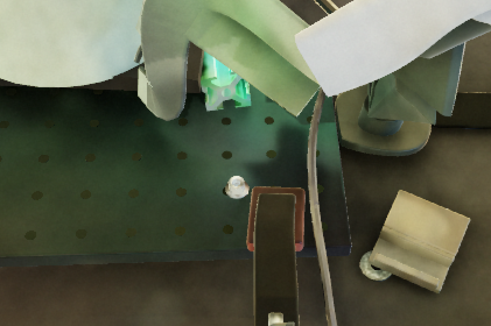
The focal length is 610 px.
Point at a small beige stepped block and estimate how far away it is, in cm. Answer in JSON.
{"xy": [413, 231], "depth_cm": 34.0}
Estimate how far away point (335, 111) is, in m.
0.397
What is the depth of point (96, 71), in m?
0.339
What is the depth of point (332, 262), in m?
0.347
